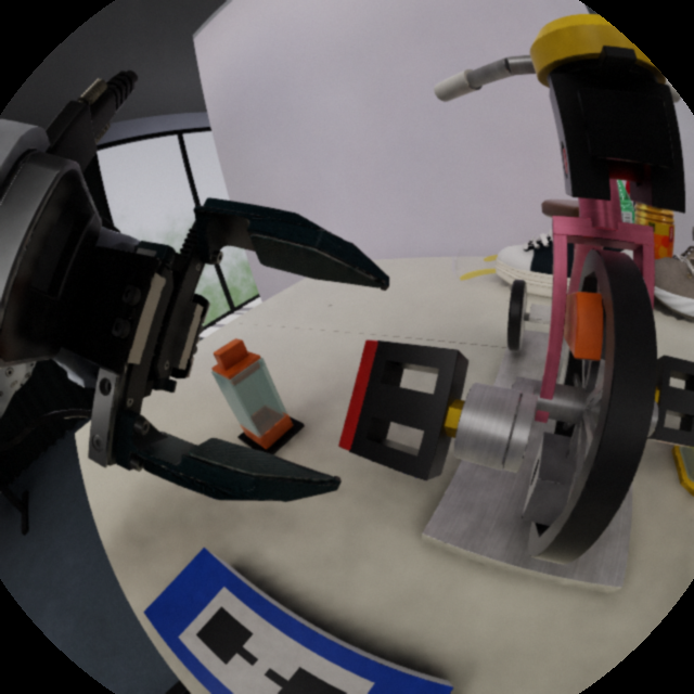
Query: How far off is the black slotted block at x=383, y=394 from the clear container at x=248, y=401?
Result: 14.1cm
Query: How far off is the orange stopper at x=229, y=358 from the trike at x=525, y=490?
Result: 22.2cm
Query: How far off is point x=618, y=487 from point x=184, y=311?
Result: 15.6cm
Query: How far off is point x=473, y=492 from point x=421, y=295?
Result: 37.1cm
Query: How far off is point x=553, y=450 from point x=84, y=438?
Result: 55.6cm
Query: Compare the orange stopper at x=229, y=358 with the black slotted block at x=383, y=394: which one is closer to the camera?
Result: the black slotted block
